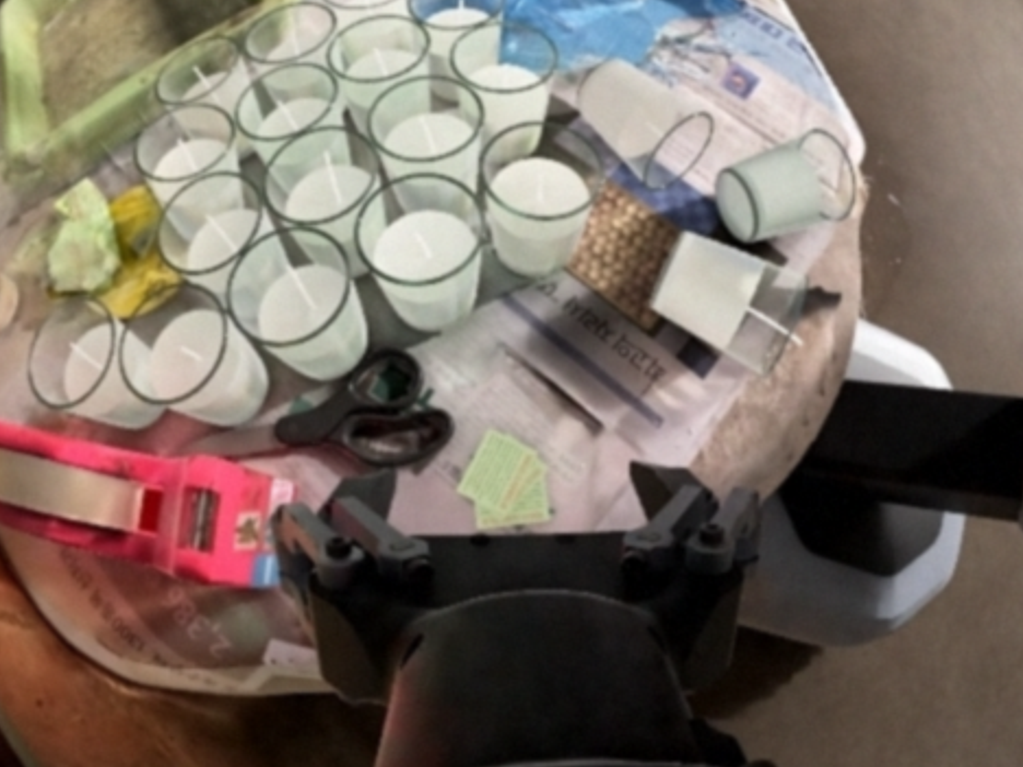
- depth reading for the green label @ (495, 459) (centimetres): 34.4
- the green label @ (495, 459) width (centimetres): 3.2
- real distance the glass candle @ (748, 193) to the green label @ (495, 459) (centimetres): 23.3
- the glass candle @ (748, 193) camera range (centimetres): 35.1
